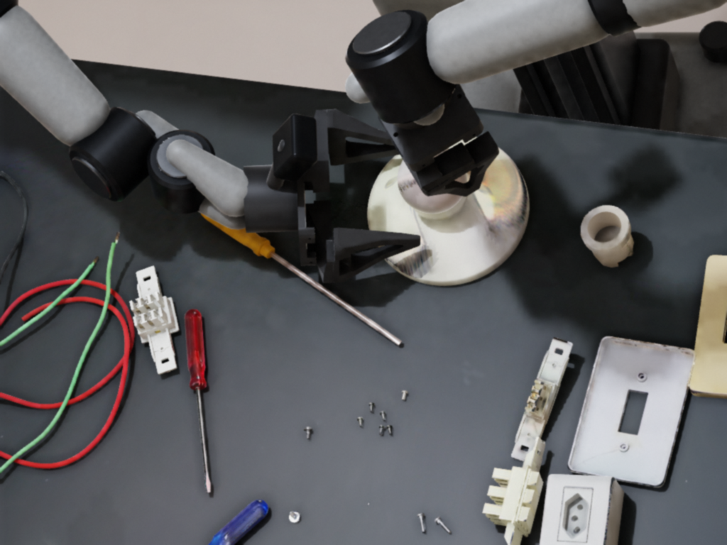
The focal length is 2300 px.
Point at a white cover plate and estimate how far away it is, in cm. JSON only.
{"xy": [658, 421], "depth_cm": 185.2}
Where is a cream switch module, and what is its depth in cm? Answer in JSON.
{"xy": [511, 507], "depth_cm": 182.7}
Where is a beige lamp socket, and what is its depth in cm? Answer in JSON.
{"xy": [610, 226], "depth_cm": 191.9}
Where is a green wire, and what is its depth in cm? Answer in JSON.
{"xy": [18, 455], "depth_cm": 200.2}
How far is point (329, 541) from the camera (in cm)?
189.5
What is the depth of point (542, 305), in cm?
192.8
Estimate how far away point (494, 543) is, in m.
1.85
